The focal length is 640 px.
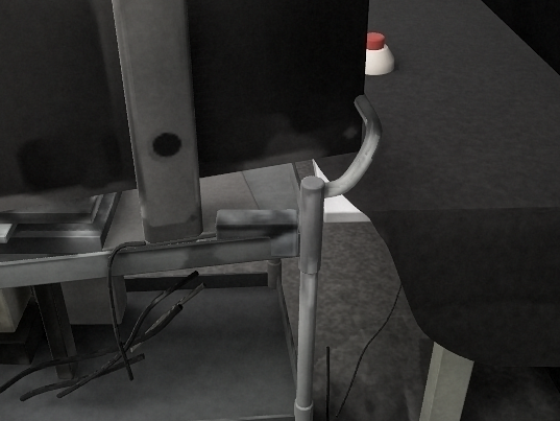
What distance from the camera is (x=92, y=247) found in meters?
0.854

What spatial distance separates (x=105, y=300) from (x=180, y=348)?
16.5 cm

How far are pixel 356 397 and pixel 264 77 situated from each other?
42.59 inches

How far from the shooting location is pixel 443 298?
3.482ft

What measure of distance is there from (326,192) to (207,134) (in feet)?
0.596

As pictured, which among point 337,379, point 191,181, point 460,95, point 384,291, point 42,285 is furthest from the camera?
point 384,291

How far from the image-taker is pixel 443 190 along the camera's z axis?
1.078 metres

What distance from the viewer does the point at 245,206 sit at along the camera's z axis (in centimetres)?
93.9

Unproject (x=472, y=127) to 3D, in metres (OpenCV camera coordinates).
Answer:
(0.378, -0.162, 1.262)

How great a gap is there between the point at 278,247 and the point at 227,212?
81 millimetres

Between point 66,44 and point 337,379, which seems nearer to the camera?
point 66,44

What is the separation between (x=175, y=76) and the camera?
29.40 inches

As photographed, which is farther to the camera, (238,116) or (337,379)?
(337,379)

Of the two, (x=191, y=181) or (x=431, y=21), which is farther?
(x=431, y=21)

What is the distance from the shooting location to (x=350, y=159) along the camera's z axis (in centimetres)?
116.0

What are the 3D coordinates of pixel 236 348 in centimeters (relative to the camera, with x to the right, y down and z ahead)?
(-8.2, 25.6, 120.7)

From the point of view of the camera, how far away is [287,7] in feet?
2.589

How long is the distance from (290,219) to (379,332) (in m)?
1.111

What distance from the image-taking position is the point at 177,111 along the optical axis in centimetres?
77.2

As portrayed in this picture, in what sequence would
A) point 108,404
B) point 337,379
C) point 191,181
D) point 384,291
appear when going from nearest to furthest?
point 191,181 → point 108,404 → point 337,379 → point 384,291

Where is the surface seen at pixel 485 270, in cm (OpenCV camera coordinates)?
(33.2, 9.6, 105.2)

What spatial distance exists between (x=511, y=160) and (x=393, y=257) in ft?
1.038

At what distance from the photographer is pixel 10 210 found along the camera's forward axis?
0.835 metres
